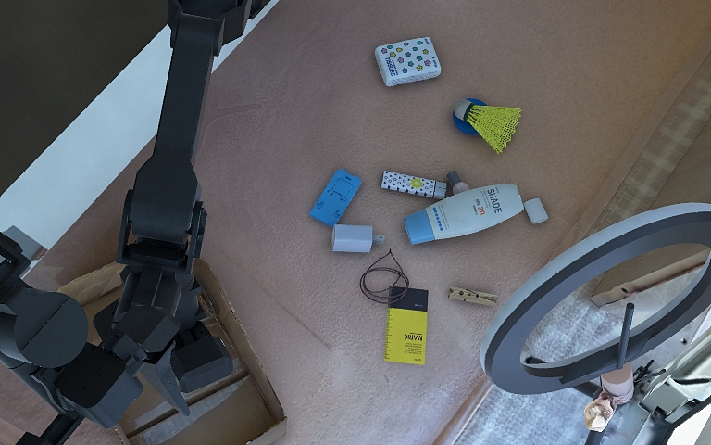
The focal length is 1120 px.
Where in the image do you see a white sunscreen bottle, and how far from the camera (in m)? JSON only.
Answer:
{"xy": [476, 212], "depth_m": 1.412}

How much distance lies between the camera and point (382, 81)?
5.023ft

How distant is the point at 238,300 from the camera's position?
137.5 centimetres

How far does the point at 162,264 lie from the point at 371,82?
0.52 m

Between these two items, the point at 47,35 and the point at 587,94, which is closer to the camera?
the point at 587,94

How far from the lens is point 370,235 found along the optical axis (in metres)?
1.39

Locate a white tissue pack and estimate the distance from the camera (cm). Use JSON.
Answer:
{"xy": [413, 64], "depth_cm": 151.9}

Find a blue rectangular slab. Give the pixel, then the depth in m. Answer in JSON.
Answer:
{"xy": [341, 195], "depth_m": 1.445}

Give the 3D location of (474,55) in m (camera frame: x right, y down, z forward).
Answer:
(0.166, -0.234, 1.565)

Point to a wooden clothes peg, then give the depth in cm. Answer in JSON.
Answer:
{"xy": [475, 297], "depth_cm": 139.9}

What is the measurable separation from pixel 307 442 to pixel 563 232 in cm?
43.6

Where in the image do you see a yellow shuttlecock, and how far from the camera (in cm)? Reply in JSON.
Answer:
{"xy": [466, 111], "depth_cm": 147.8}

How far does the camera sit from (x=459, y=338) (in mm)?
1383

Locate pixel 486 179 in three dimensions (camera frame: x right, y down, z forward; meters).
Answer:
(0.174, -0.057, 1.483)

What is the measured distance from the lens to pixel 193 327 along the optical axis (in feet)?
4.05

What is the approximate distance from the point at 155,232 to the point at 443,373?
0.43 metres

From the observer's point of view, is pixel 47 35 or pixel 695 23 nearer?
pixel 695 23

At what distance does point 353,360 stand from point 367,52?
44.5cm

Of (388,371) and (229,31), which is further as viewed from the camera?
(388,371)

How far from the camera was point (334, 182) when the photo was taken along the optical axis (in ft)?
4.76

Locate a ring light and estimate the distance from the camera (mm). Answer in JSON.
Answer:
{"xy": [685, 223], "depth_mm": 945}

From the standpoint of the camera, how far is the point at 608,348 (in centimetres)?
112.0

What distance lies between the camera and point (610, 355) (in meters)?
1.12
